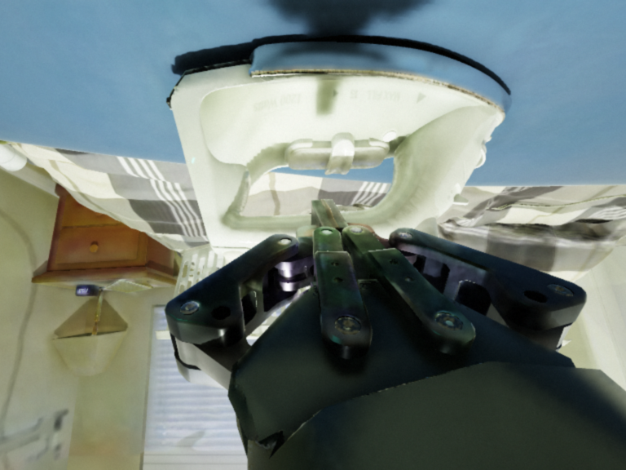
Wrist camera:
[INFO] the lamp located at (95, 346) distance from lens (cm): 158
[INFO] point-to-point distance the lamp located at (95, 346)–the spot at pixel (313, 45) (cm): 203
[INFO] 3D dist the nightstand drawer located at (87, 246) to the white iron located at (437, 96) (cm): 192
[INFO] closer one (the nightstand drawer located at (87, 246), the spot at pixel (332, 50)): spot at pixel (332, 50)
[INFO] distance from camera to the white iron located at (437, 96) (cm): 21
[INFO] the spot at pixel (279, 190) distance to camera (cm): 48
